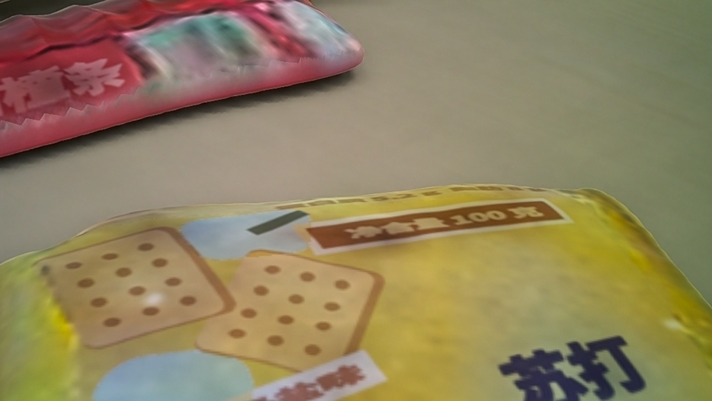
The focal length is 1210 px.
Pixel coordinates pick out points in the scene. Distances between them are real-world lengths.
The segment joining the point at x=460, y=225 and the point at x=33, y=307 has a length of 91 millimetres.
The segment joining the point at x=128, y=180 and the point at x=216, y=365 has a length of 103 millimetres.
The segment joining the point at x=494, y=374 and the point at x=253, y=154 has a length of 125 millimetres.
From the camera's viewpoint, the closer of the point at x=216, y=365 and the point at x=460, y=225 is the point at x=216, y=365.
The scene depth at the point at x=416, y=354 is 223 millimetres.
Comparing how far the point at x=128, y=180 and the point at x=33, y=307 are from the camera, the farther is the point at x=128, y=180.
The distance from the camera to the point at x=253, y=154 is 325 millimetres.
